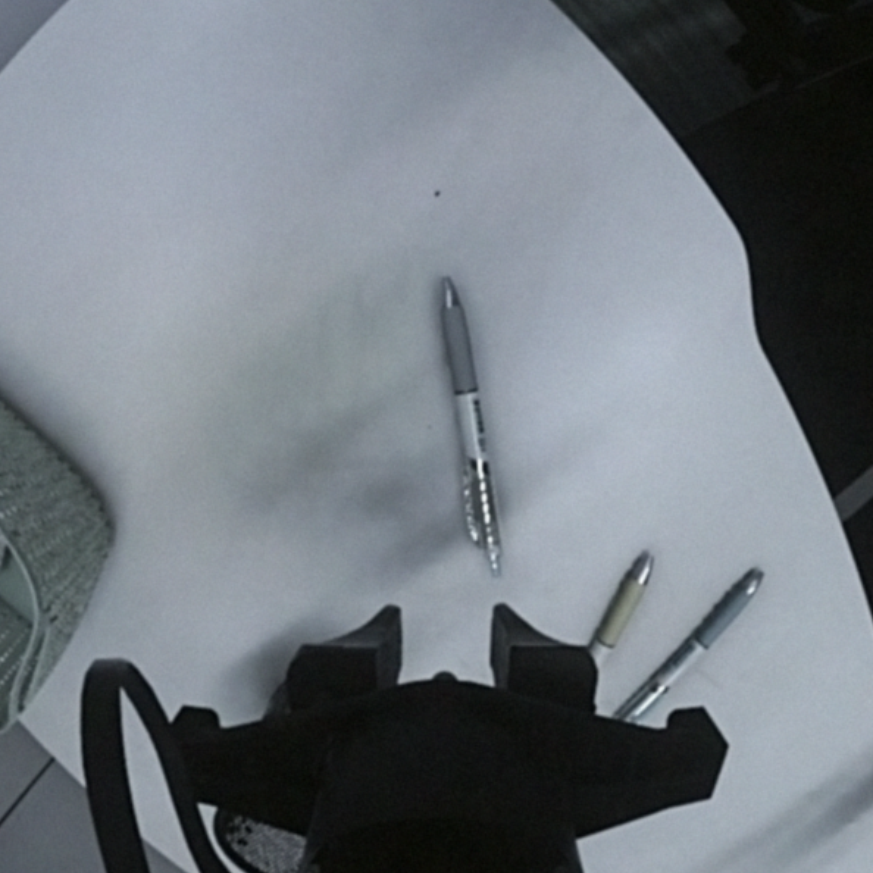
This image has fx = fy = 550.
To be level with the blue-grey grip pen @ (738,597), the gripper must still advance 70 mm.
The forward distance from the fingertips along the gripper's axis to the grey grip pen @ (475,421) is 66 mm.
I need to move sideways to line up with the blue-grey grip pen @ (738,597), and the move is 168 mm right.
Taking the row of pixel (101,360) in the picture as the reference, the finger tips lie below it.
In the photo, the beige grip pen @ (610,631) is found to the right of the gripper.
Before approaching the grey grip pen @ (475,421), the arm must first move 14 mm right and 72 mm up.
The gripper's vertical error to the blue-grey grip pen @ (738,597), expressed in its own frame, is 24 mm down.
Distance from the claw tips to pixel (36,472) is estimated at 220 mm.
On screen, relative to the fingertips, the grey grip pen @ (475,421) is higher.
